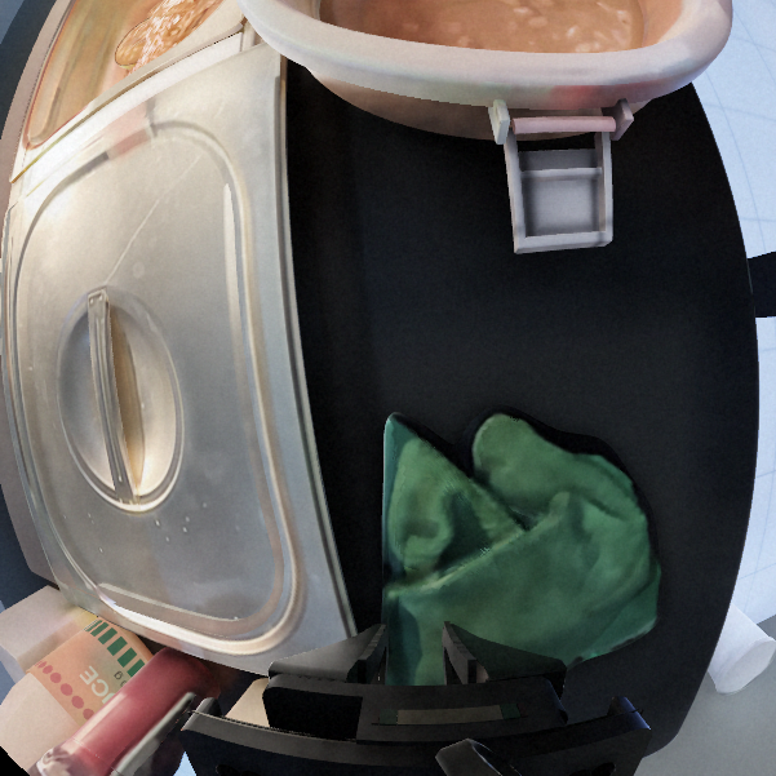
- How far forward is the steel tray lid @ (160, 517), measured from the fingertips along where the gripper points? Round it.
- For the fingertips to be even with the steel tray lid @ (160, 517), the arm must advance 3 cm.
- What's the left-right, up-down, front-back correction to get the jaws on pixel (44, 602)? Round it.
- I can touch pixel (44, 602) with my fingertips by moving 34 cm to the left, 10 cm down and 6 cm forward.
- Going 4 cm along the direction the fingers point: short of pixel (338, 526) still?
- no
- The steel tray lid @ (160, 517): lateral and vertical shift needed to align the TCP? Round it.
- Relative to where the gripper currently aims, the steel tray lid @ (160, 517) lies 14 cm to the left and 4 cm up.
- I want to touch pixel (438, 402). How should I move, in my own frame? Round it.
- My fingers reach pixel (438, 402) once I move 1 cm to the right, 10 cm up and 1 cm forward.
- Lateral offset, tool tip to pixel (338, 526)? Round it.
- The left-right offset of pixel (338, 526) with respect to the end effector is 4 cm to the left.
